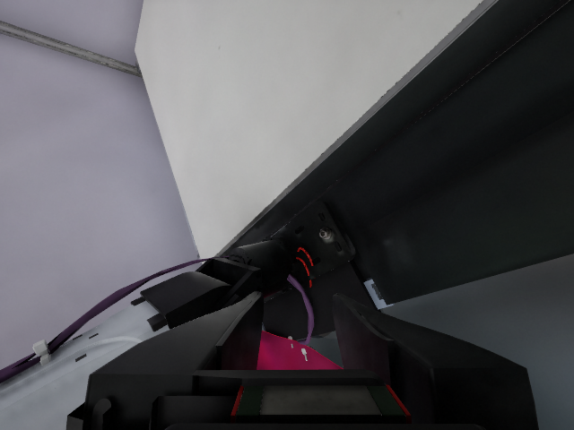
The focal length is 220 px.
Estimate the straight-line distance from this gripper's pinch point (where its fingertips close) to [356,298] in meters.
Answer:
0.119

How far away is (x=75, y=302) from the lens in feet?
1.254

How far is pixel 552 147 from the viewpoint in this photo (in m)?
0.134

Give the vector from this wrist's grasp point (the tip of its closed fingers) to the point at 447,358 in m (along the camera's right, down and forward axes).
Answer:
(0.030, -0.026, -0.073)

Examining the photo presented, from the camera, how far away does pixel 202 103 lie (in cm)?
41.5

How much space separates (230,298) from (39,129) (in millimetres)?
604

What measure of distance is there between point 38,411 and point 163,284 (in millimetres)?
100

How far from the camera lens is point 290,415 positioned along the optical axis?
0.036 meters

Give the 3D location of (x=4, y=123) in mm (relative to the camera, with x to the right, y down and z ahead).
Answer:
(-552, -179, 436)

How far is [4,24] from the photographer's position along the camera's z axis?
0.521 metres

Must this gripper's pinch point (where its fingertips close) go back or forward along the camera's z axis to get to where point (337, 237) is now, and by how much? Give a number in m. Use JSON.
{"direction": "forward", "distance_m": 0.101}

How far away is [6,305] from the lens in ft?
1.100

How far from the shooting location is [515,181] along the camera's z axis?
0.145 m

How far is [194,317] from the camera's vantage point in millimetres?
173

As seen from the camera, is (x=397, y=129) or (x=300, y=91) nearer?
(x=397, y=129)

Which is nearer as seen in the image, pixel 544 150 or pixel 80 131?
pixel 544 150

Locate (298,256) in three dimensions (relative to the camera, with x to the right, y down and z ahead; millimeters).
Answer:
(13, 49, 262)

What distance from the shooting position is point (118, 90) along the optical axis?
2.105ft

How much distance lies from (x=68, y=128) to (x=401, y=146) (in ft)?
2.237

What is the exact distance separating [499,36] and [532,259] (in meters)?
0.151

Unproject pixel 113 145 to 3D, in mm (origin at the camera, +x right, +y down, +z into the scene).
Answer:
(-426, -171, 549)

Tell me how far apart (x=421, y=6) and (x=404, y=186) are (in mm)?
138

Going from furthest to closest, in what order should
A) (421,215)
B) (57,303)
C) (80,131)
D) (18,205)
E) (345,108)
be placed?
(80,131)
(18,205)
(57,303)
(345,108)
(421,215)

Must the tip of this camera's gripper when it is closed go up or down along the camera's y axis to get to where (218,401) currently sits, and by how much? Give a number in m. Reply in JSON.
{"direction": "up", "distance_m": 0.023}

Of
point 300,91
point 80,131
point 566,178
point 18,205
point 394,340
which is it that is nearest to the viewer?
point 394,340

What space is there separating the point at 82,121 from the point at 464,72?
72.7 centimetres

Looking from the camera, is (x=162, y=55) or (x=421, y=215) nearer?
(x=421, y=215)
